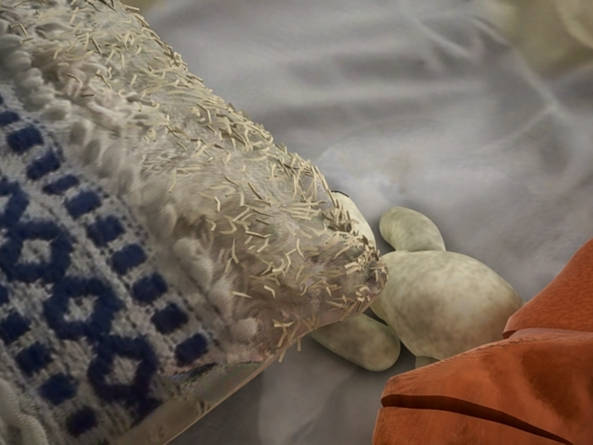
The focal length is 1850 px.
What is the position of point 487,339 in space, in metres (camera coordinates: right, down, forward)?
(0.106, 0.065, 1.034)

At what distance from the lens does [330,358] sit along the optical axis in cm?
108.4

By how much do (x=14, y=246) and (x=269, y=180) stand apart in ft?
0.474

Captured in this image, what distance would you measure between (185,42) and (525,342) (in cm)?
42.0

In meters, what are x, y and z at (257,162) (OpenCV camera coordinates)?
(-0.022, -0.034, 1.031)

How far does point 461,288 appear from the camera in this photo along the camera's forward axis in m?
1.039

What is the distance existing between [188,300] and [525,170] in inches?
10.67

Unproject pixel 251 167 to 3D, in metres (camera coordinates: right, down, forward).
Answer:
(-0.025, -0.031, 1.026)

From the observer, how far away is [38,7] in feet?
3.670

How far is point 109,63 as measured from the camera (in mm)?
1092

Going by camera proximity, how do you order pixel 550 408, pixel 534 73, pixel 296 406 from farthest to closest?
pixel 534 73
pixel 296 406
pixel 550 408

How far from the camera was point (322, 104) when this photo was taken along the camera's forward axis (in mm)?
1206

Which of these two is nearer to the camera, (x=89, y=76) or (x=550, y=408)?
(x=550, y=408)

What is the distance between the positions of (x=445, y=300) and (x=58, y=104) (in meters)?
0.247

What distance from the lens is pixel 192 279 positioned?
984 mm

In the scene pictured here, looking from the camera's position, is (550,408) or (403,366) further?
(403,366)

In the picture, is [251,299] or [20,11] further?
[20,11]

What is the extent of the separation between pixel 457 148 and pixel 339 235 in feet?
0.655

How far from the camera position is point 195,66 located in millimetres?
1227

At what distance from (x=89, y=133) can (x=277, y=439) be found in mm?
203

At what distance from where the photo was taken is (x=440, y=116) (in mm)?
1191

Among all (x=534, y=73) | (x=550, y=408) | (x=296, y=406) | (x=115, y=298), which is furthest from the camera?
(x=534, y=73)

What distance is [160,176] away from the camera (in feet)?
3.299
